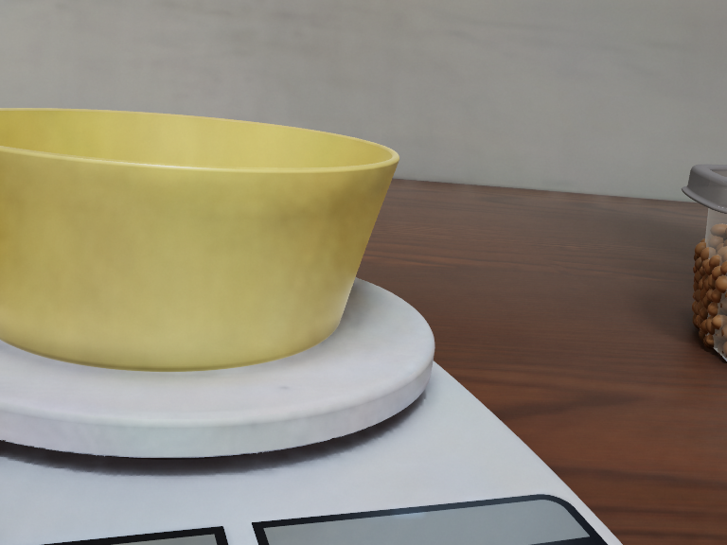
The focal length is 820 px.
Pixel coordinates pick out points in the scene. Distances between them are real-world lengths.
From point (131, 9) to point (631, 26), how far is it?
47.6 cm

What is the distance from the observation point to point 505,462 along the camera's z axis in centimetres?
18.9

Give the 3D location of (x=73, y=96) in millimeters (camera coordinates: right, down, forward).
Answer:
(-269, -163, 756)

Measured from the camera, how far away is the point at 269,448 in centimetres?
16.9

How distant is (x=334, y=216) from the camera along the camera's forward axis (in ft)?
0.601

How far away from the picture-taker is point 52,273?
0.170 meters

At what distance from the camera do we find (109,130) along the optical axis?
26.0 cm

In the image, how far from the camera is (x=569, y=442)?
256 mm

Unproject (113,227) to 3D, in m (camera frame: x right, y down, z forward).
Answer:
(-0.050, -0.009, 0.163)

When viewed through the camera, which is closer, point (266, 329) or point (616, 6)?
point (266, 329)

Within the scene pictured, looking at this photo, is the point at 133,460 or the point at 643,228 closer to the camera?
the point at 133,460

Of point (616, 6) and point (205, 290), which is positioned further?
point (616, 6)

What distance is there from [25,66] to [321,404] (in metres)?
0.679

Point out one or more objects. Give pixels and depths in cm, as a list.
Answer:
- yellow bowl [205,237]: 16.7 cm
- beans [709,268]: 35.9 cm

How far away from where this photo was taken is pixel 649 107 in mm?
819

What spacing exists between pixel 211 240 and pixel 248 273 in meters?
0.012

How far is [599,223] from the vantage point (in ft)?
2.172

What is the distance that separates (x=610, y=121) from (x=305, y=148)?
627 millimetres
